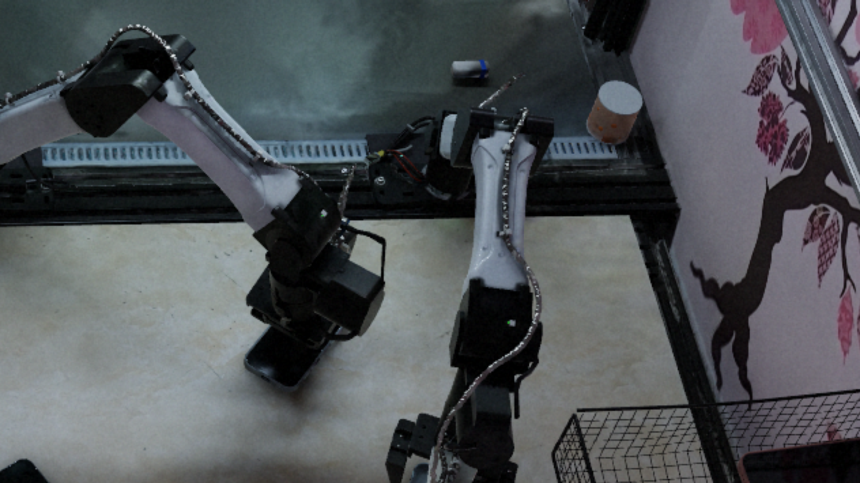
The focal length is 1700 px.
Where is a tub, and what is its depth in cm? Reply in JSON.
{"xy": [603, 121], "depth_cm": 230.1}
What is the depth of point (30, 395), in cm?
196.2
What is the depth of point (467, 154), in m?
1.85
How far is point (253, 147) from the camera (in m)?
1.79
